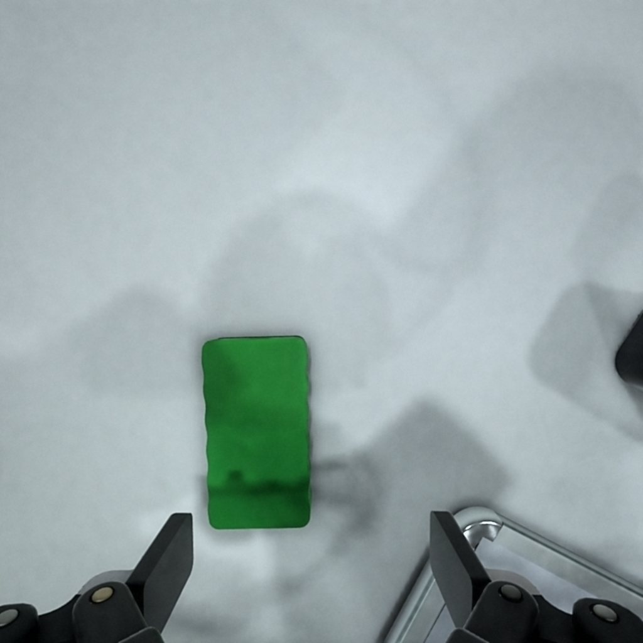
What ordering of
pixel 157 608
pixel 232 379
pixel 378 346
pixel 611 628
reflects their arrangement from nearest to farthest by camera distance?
pixel 611 628
pixel 157 608
pixel 232 379
pixel 378 346

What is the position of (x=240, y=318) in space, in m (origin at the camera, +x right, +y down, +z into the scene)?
(-0.047, -0.002, 0.217)

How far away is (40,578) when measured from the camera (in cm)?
22.2

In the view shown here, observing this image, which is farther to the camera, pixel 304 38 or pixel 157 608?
pixel 304 38

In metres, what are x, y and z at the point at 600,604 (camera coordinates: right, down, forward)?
(0.065, 0.066, 0.087)

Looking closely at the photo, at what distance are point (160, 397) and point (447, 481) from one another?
176mm

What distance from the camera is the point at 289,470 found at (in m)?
0.199

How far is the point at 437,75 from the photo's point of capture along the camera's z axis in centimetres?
21.4

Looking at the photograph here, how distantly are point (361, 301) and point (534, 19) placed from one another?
7.43 inches

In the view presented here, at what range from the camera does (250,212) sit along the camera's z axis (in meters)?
0.216

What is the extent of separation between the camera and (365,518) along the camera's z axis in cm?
22.0

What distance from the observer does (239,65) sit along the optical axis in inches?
8.42

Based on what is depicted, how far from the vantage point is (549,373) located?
21.7 centimetres

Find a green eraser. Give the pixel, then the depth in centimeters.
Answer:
(262,439), 19.8 centimeters

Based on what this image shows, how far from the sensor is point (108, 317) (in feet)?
0.714

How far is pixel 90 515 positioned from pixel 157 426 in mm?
67

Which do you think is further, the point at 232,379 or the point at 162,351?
the point at 162,351

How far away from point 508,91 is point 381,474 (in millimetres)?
233
